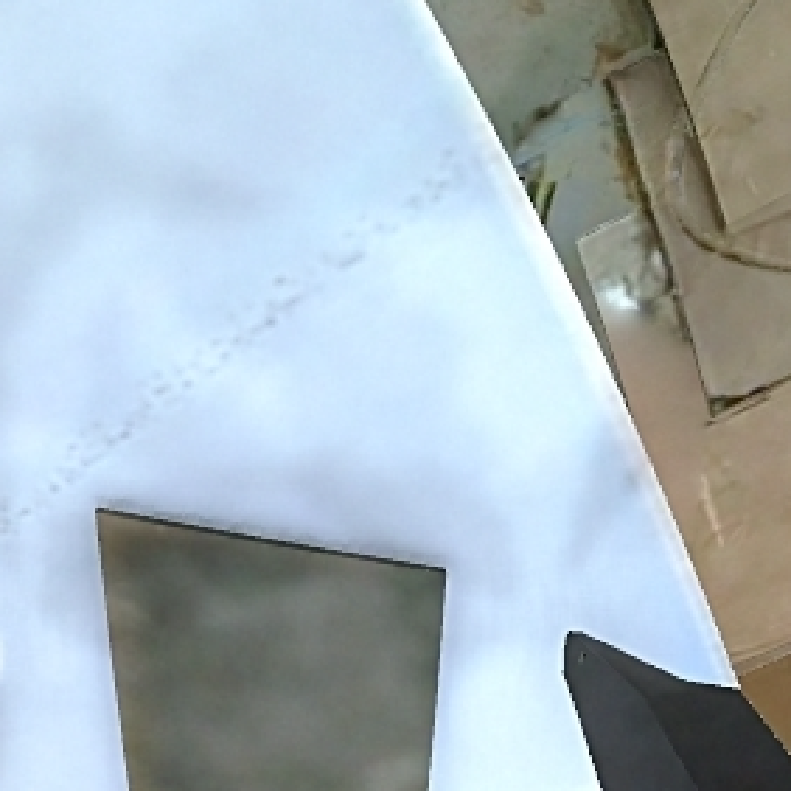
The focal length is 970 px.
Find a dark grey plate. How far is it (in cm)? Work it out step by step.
Location: (295, 744)
Edge pixels: (120, 720), (431, 746)
Span in the image = √((431 − 120)² + (746 − 720)²) = 312 px
Physical span ≈ 5.4 cm
Distance = focal length × physical span / span in the image = 970 × 5.4 / 312 = 16.8 cm
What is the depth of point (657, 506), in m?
0.139
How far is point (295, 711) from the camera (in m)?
0.156
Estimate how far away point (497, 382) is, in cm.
12.9
